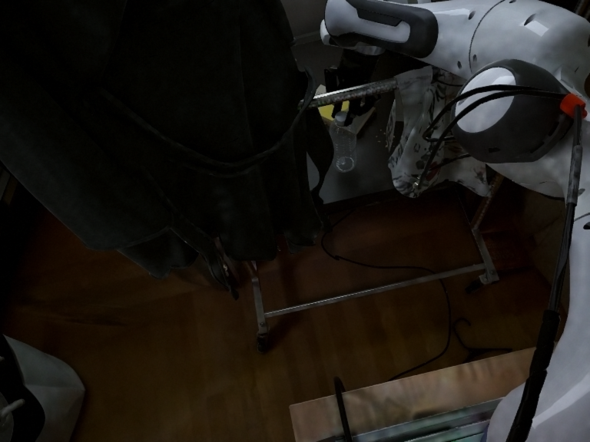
What's farther from the viewpoint: pixel (279, 220) or the clothes rack at (473, 219)? The clothes rack at (473, 219) is more distant.
I want the depth gap: how far behind pixel (114, 28) is pixel (101, 122) (metres)? By about 0.09 m.
Estimate how far from the lens the hanger at (482, 351) is. [metres] Roughly 1.45 m from the viewpoint.
So how far away from us is pixel (279, 324) in this picture (metres)? Close to 1.56 m.
depth from camera for pixel (267, 383)
[metres] Roughly 1.49 m.
